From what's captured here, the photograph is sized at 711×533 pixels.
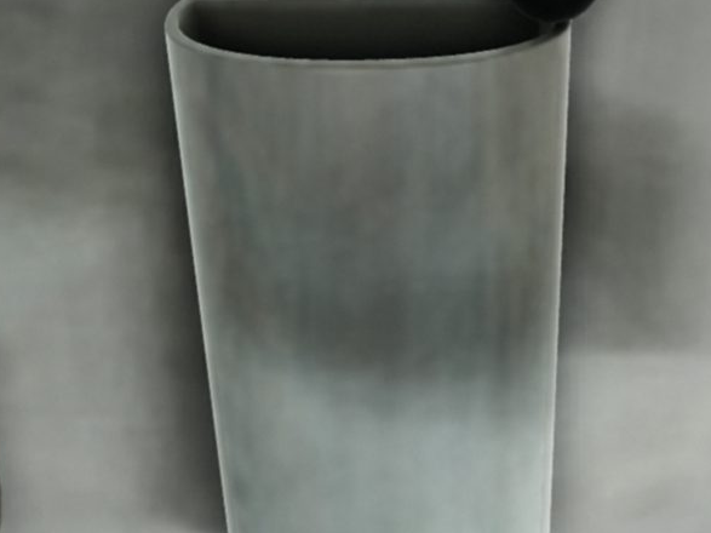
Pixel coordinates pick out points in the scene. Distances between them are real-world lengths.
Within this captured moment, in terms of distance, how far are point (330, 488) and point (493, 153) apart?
0.029m

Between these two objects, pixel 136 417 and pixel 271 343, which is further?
pixel 136 417

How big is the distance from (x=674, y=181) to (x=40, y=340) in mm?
54

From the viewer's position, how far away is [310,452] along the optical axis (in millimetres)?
93

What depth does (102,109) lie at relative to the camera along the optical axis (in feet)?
0.314

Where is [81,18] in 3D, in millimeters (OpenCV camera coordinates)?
(-20, -18, 92)

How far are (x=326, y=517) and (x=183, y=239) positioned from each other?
25mm

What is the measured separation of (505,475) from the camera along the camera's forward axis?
0.313 feet

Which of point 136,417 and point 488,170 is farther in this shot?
point 136,417

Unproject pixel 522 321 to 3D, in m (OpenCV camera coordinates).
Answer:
(0.012, 0.004, 0.089)

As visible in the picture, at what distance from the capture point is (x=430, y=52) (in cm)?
9.1

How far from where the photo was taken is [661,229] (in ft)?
0.330

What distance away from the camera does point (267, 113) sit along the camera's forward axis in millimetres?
80

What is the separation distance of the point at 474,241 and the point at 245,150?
0.016m

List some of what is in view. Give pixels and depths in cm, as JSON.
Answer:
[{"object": "light grey flattened cylinder", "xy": [355, 311], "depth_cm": 8.6}]

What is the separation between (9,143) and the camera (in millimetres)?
97

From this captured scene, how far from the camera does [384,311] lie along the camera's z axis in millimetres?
86
